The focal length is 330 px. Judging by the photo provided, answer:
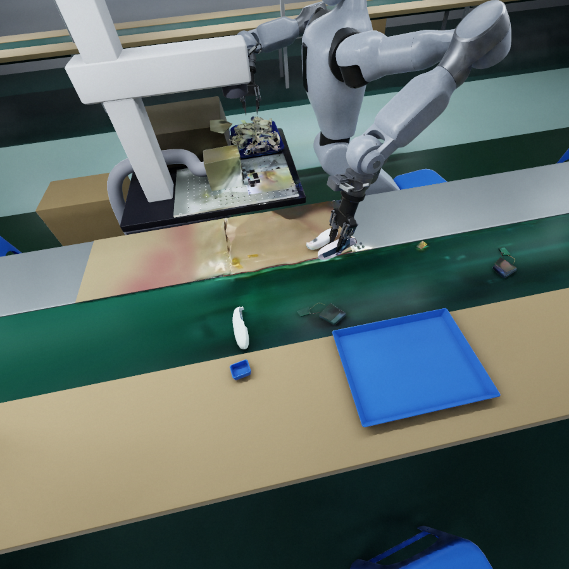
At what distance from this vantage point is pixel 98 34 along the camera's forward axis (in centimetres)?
93.3

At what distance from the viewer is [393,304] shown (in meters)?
1.006

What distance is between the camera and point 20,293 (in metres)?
1.144

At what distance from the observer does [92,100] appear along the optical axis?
1054 mm

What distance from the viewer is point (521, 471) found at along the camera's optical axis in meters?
1.293

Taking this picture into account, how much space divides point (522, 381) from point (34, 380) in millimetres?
1279

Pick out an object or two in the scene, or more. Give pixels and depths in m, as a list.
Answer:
- perforated metal board [281, 185]: 1.373 m
- brown cardboard sheet [197, 255]: 1.191 m
- blue tray [429, 381]: 0.837 m
- brown box [224, 164]: 1.311 m

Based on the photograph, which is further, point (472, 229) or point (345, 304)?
point (472, 229)

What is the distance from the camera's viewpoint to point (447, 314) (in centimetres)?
94.0

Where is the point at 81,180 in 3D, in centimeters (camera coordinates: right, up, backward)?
(-130.5, 67.3, -214.9)

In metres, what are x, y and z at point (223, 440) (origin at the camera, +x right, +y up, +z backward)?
(-0.140, -0.361, -0.794)

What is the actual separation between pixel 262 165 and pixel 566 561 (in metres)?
1.821

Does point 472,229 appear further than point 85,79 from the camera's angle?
Yes

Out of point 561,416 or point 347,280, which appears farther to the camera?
point 347,280

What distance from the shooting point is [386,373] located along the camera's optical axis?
85.9 cm

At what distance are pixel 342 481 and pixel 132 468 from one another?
0.863 meters

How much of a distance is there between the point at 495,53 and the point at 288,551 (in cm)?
159.9

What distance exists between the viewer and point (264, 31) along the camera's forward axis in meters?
1.416
